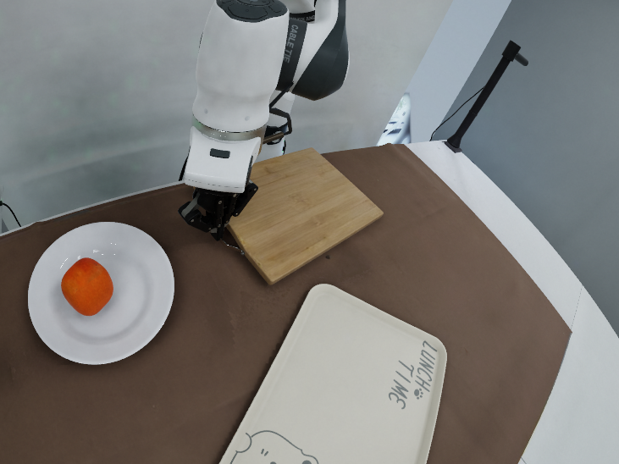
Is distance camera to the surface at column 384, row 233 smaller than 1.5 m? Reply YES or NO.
YES
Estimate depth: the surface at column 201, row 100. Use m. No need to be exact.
0.29 m
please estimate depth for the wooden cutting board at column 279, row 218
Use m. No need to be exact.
0.55 m
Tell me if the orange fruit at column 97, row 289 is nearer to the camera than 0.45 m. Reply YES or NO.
YES
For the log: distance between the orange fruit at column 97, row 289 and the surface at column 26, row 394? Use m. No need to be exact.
0.19 m
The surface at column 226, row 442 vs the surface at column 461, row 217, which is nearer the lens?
the surface at column 226, row 442
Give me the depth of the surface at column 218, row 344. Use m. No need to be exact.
0.40 m
